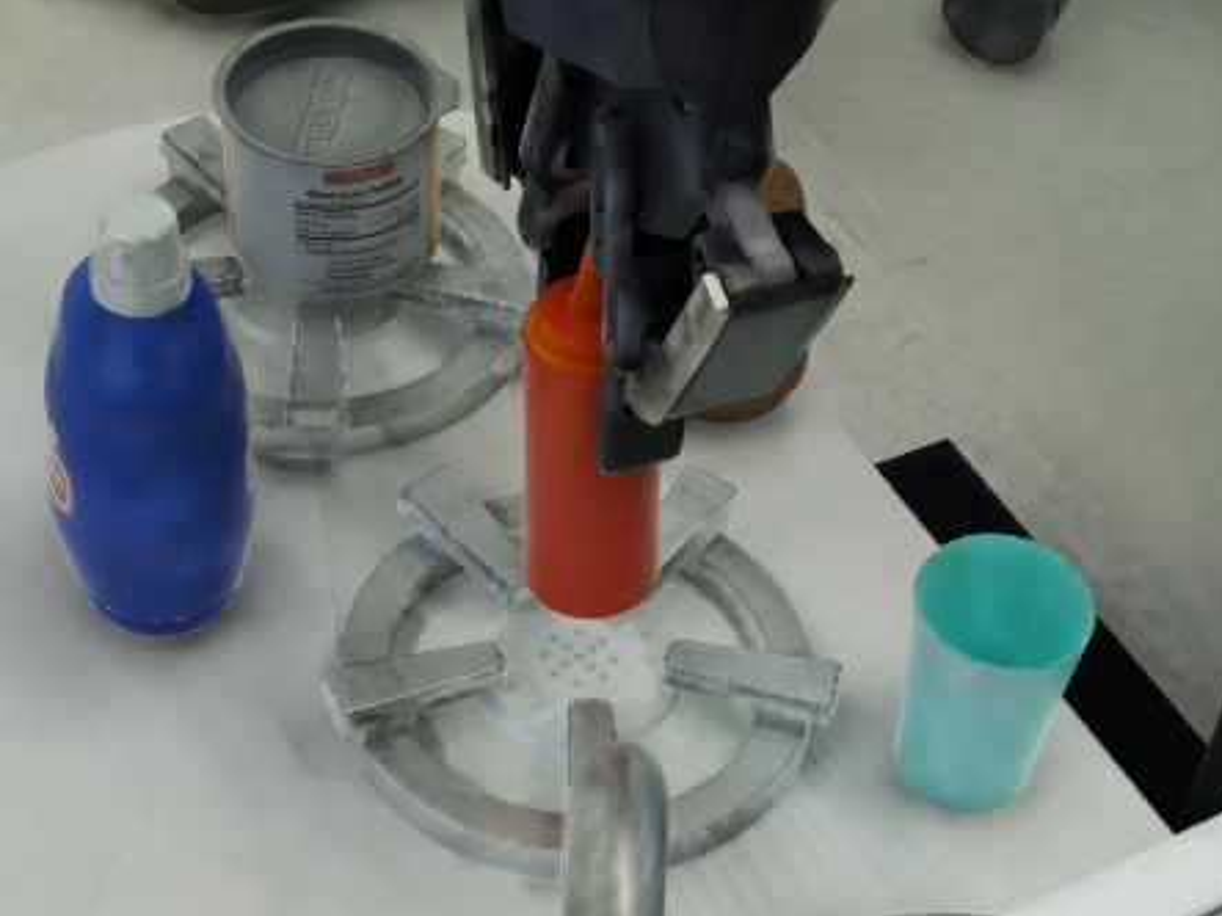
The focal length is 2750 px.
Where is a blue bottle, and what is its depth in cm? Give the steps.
Pixel: (177, 536)
Opposite edges: (47, 445), (251, 445)
Apparent size = 251 - 47 = 204 px
Physical size ≈ 5.2 cm
Distance = focal length × physical size / apparent size = 2750 × 5.2 / 204 = 70.1 cm
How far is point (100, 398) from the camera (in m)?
0.695
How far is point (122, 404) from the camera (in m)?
0.695
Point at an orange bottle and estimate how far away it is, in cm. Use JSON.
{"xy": [575, 555], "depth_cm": 69.5}
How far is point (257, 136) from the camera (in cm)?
80.1
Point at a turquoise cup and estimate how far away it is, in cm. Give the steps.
Pixel: (975, 713)
Opposite edges: (977, 813), (1013, 535)
Apparent size = √((1013 - 977)² + (813 - 535)²) = 280 px
Physical size ≈ 7.8 cm
Distance = focal length × physical size / apparent size = 2750 × 7.8 / 280 = 76.6 cm
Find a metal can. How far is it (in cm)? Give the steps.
Pixel: (351, 219)
Opposite edges: (229, 209), (438, 209)
Apparent size = 438 - 229 = 209 px
Physical size ≈ 6.1 cm
Distance = focal length × physical size / apparent size = 2750 × 6.1 / 209 = 80.3 cm
